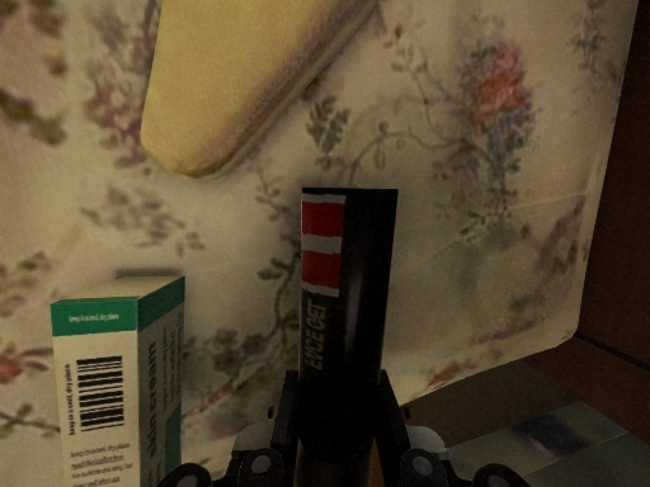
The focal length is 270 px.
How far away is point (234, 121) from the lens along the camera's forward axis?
8.9 cm

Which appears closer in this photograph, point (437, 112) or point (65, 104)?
point (65, 104)

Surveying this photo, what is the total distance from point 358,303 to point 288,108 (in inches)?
3.50

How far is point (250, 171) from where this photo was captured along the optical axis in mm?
121

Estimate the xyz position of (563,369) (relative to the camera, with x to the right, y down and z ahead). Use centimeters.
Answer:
(20.7, 11.0, 23.0)

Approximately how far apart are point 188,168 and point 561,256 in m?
0.23

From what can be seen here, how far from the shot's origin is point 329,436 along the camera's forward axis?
98mm

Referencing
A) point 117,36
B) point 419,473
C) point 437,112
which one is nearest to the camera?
point 419,473

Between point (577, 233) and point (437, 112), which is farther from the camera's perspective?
point (577, 233)

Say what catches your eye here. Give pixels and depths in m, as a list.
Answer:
- small box (97, 365): 0.092 m
- black tube (352, 320): 0.096 m

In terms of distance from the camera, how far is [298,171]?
0.13 m

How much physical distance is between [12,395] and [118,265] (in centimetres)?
7.3

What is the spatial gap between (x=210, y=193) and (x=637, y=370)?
0.29 metres

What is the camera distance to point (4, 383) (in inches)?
4.47

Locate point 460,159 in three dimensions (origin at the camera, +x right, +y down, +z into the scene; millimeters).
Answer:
(75, -47, 147)

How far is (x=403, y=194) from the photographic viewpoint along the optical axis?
142 millimetres

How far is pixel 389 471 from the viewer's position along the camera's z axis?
0.09 metres

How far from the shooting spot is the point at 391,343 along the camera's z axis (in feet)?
0.52
